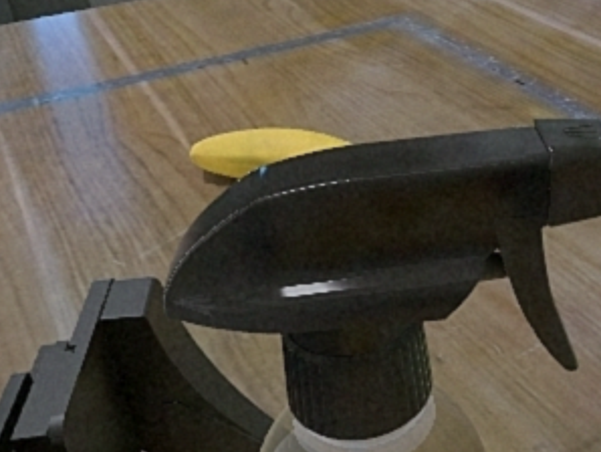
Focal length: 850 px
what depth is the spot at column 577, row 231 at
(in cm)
44.7 centimetres
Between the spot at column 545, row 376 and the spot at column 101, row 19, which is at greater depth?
The spot at column 101, row 19
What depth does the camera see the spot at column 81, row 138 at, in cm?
62.1 centimetres
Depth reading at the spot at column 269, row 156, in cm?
50.7 centimetres
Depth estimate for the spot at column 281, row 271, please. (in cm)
16.6 centimetres
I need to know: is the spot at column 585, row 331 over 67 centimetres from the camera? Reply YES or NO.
NO
